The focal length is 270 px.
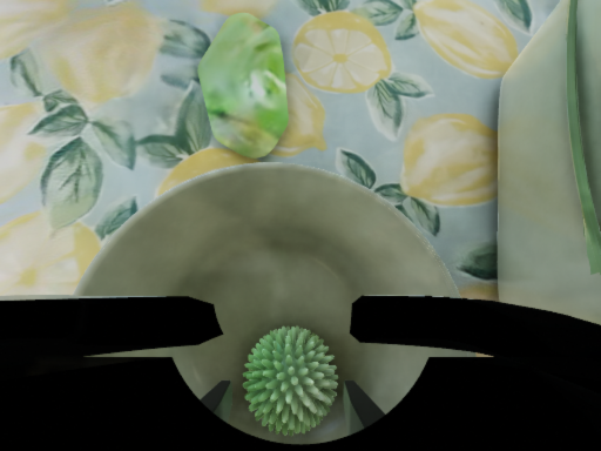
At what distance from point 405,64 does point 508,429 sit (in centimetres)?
24.1

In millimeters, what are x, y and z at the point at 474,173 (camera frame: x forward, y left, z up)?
(185, -121, 36)

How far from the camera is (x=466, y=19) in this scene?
0.706 ft

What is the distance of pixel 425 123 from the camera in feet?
0.628

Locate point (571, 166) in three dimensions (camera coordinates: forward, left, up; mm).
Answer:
(127, -129, 28)

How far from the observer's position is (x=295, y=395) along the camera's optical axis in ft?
0.365

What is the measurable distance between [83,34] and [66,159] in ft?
0.323

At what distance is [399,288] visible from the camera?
12.8cm

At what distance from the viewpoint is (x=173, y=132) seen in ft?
0.591

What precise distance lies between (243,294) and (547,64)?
8.31 inches

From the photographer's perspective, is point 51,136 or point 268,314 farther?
point 51,136

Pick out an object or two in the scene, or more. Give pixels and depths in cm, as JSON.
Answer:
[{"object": "spiky green ball", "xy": [288, 381], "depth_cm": 11.2}, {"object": "green wrapper", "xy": [249, 51], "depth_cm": 18.7}]

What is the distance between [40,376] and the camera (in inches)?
0.57

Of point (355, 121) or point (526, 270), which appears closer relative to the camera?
point (526, 270)

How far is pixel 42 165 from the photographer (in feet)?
0.560

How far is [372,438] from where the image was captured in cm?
1.4

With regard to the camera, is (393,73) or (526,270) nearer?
(526,270)

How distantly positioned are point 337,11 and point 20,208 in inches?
10.27
